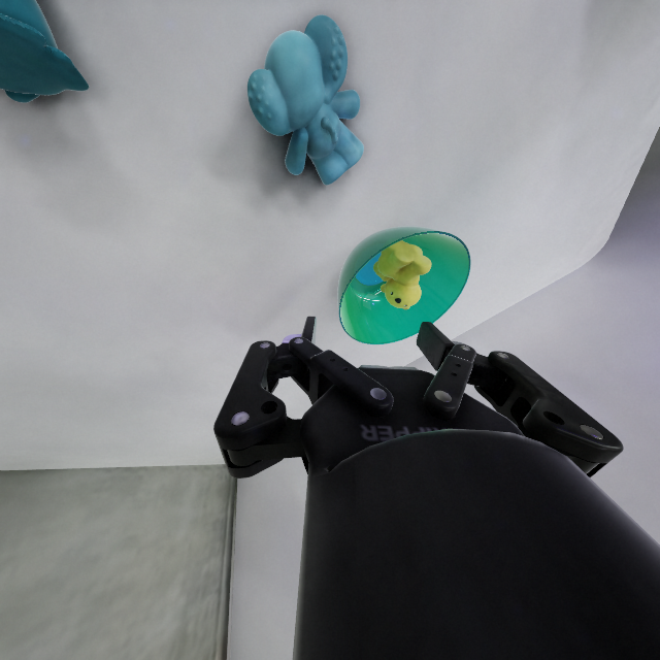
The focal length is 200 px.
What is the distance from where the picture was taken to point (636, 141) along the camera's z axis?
24.0 centimetres

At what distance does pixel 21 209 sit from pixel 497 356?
1.211ft

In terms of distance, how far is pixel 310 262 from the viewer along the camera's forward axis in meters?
0.253

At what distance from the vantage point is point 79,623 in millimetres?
409

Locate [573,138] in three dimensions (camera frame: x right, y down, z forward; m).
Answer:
(0.274, -0.215, 0.221)

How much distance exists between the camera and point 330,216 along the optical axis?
0.719 feet

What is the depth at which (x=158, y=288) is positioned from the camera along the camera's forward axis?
0.232m

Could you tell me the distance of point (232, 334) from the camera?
1.014 feet

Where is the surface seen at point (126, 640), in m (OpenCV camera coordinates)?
(-0.450, 0.687, 0.435)

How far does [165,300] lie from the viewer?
0.244 m

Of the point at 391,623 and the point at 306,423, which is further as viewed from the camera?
the point at 306,423

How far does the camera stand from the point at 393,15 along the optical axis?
13.7 cm

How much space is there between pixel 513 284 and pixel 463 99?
336 mm

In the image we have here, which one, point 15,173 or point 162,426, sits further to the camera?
point 162,426

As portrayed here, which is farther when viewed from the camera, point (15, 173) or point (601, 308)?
point (601, 308)

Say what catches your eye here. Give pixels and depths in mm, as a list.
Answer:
- light blue toy (294, 60): 119 mm
- yellow toy (403, 276): 242 mm

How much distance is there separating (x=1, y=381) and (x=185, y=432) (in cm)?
31.5

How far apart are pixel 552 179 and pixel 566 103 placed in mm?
79
